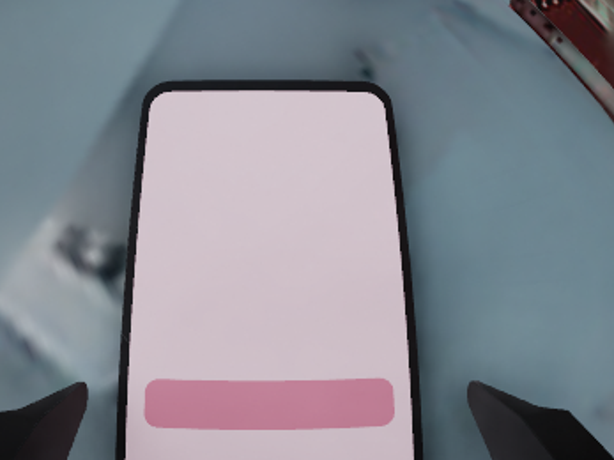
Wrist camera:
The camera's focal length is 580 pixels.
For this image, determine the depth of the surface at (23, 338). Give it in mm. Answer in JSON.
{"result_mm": 167}
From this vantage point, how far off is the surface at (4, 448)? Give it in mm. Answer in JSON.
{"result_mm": 97}
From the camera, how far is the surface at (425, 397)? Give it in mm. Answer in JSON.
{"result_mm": 171}
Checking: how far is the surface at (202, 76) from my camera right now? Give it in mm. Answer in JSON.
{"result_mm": 206}
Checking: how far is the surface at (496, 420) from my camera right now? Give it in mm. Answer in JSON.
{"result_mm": 131}
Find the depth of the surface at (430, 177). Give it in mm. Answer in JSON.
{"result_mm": 198}
